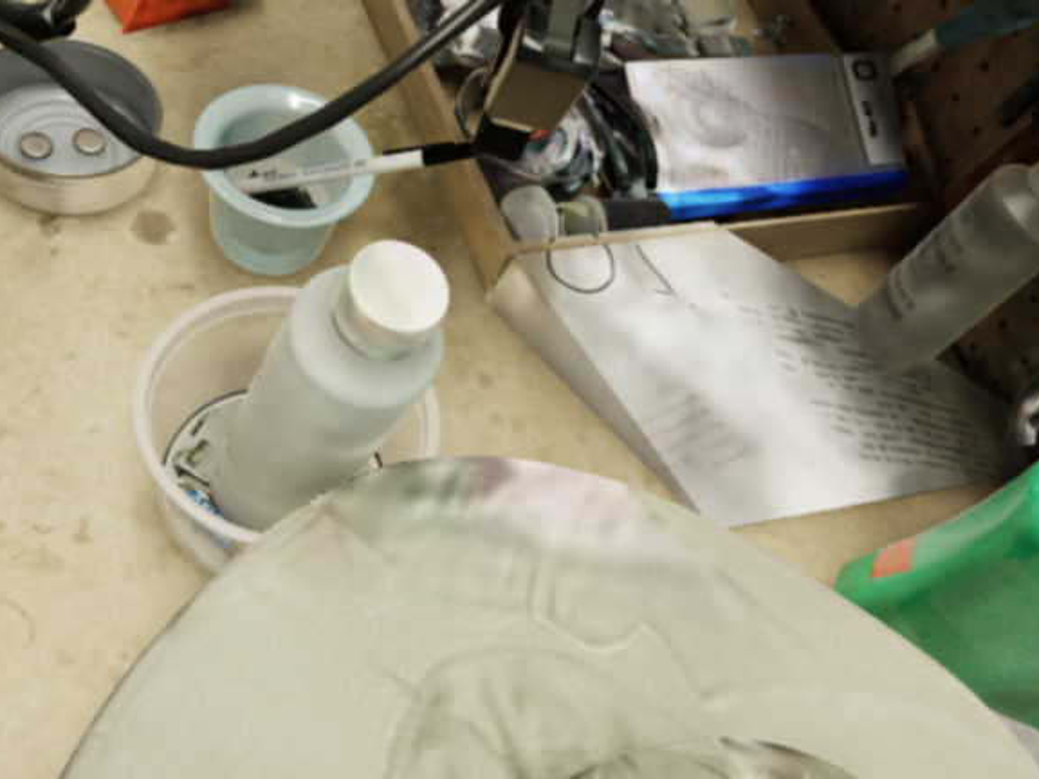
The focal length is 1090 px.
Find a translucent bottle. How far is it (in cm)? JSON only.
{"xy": [993, 233], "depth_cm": 51.9}
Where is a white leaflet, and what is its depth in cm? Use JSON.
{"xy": [626, 329], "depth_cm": 54.9}
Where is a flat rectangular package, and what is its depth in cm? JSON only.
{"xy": [781, 107], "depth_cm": 64.5}
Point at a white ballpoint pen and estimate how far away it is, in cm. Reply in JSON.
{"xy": [415, 155], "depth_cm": 49.0}
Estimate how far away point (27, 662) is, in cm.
41.1
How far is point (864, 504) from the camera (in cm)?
57.8
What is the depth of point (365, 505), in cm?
40.1
